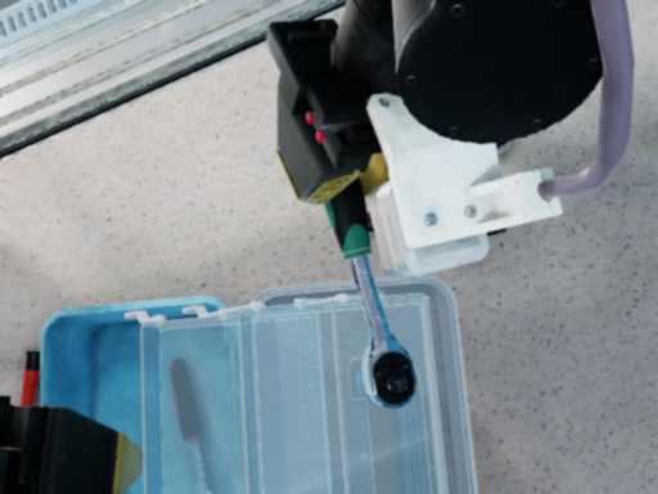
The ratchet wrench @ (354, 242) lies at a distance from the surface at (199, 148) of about 27.7 cm.
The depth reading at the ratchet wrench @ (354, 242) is 36.0 cm.
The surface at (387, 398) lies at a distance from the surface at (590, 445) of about 24.0 cm.
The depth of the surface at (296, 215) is 56.4 cm.
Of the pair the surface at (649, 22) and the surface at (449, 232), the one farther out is the surface at (649, 22).
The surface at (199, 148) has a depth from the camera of 58.7 cm.
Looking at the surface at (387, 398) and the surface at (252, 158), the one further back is the surface at (252, 158).
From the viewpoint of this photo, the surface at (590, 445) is 50.2 cm away.
